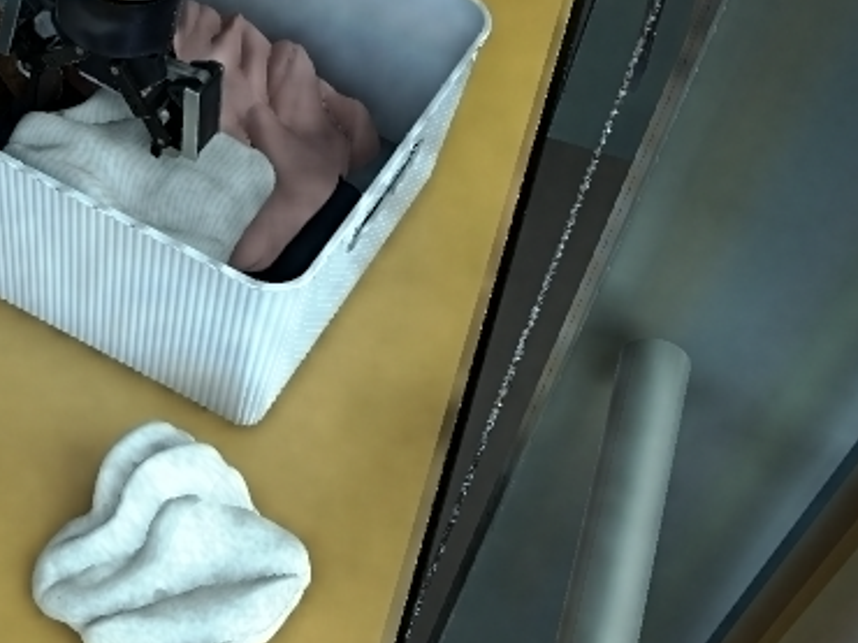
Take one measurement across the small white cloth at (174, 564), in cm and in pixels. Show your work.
Physical size ~ 13.0 cm
Edges: (91, 508), (275, 631)
Size in the image = sqrt((275 - 91)**2 + (631 - 508)**2) = 221 px
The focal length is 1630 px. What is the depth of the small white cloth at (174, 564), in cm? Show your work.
Depth = focal length * physical size / size in the image = 1630 * 13.0 / 221 = 95.9 cm
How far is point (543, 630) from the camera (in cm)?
116.4
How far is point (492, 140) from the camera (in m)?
1.214
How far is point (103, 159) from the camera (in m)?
1.018
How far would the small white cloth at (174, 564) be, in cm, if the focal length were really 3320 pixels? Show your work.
Depth = focal length * physical size / size in the image = 3320 * 13.0 / 221 = 195.3 cm
